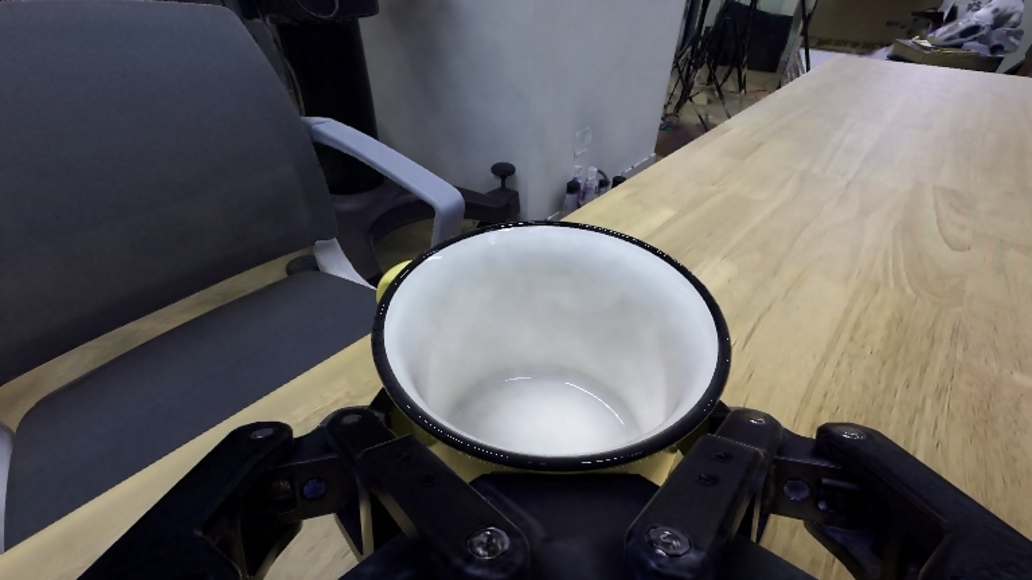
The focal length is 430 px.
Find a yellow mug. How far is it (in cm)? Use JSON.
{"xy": [574, 343], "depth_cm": 18.2}
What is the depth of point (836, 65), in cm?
89.5
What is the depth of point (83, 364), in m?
1.146
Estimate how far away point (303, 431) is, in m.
0.214
